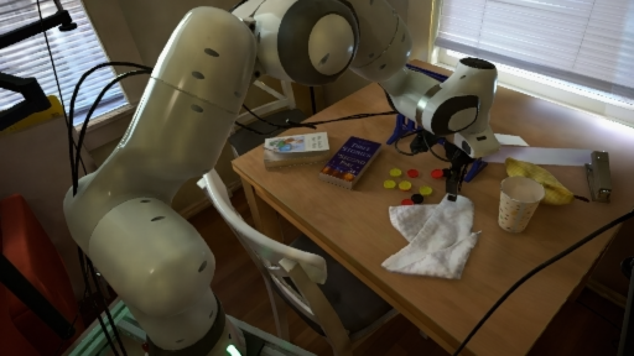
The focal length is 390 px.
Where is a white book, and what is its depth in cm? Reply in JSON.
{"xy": [318, 150], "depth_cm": 114.1}
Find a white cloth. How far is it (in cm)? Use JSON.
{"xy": [437, 234], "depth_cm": 91.5}
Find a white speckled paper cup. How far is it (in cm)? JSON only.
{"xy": [514, 189], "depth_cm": 90.5}
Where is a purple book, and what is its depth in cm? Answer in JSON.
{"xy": [354, 151], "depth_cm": 114.8}
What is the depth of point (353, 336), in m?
1.06
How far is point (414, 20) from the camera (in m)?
1.57
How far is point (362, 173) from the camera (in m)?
1.10
